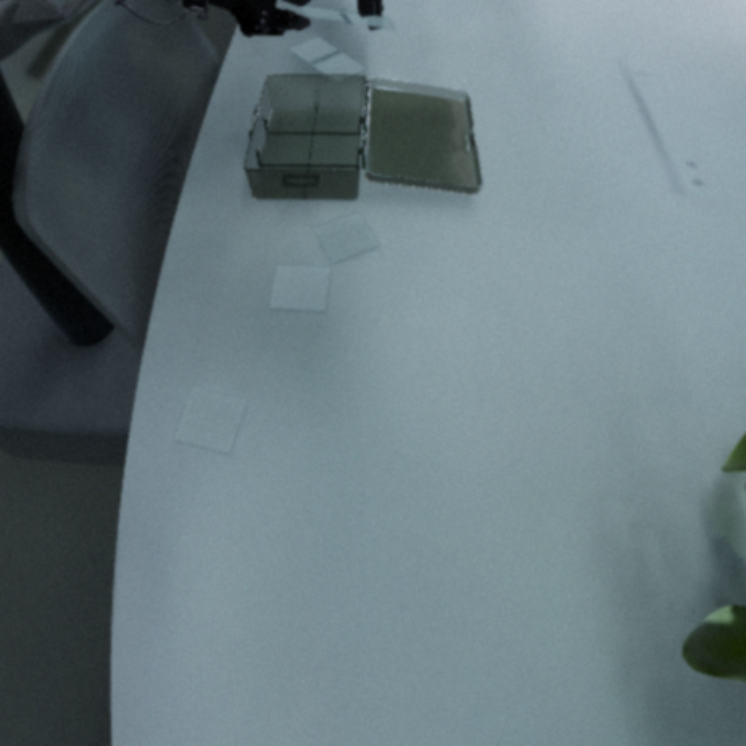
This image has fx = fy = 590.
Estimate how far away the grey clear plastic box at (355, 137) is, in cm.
64.5
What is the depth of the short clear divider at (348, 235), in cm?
57.9
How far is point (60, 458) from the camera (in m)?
1.002
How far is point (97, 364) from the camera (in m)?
0.956
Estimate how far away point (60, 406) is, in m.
0.902
